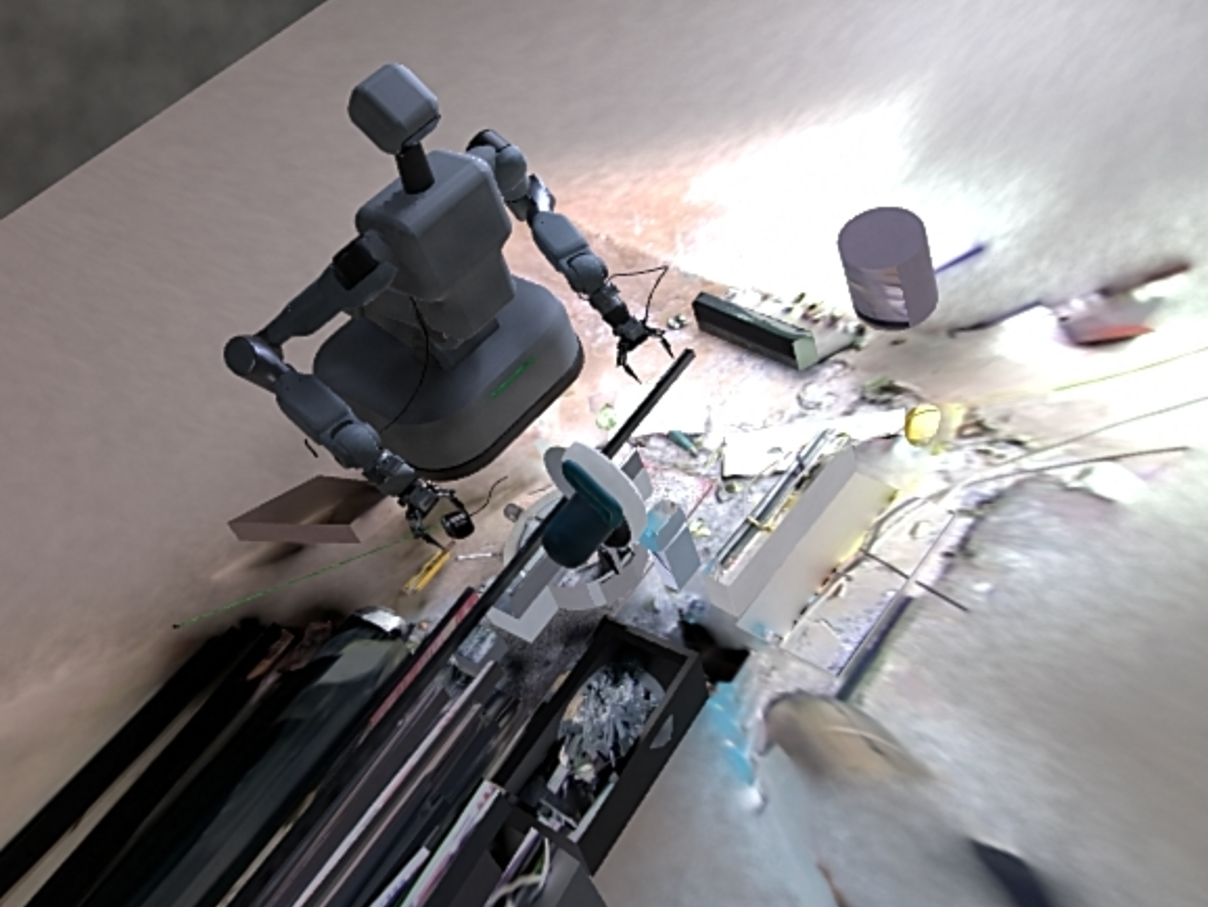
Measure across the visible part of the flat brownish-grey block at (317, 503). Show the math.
True size ~ 18.2 cm
Opposite edges: (317, 474), (317, 542)
Size in pixels = 542 - 474 = 68 px
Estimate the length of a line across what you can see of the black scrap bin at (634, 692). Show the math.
True size ~ 27.1 cm
Opposite edges: (542, 700), (658, 775)
Size in pixels = sqrt((658 - 542)**2 + (775 - 700)**2) = 138 px
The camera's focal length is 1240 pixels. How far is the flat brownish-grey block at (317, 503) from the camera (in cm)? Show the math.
Depth = focal length * true size / size in pixels = 1240 * 18.2 / 68 = 331.9 cm
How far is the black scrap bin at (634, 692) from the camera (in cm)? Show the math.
Depth = focal length * true size / size in pixels = 1240 * 27.1 / 138 = 243.5 cm
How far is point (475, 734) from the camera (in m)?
2.54
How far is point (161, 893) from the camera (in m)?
2.41
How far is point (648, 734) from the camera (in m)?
2.33
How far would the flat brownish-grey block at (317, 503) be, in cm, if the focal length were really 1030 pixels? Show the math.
Depth = focal length * true size / size in pixels = 1030 * 18.2 / 68 = 275.7 cm
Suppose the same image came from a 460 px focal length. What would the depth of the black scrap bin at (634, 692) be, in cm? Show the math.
Depth = focal length * true size / size in pixels = 460 * 27.1 / 138 = 90.3 cm
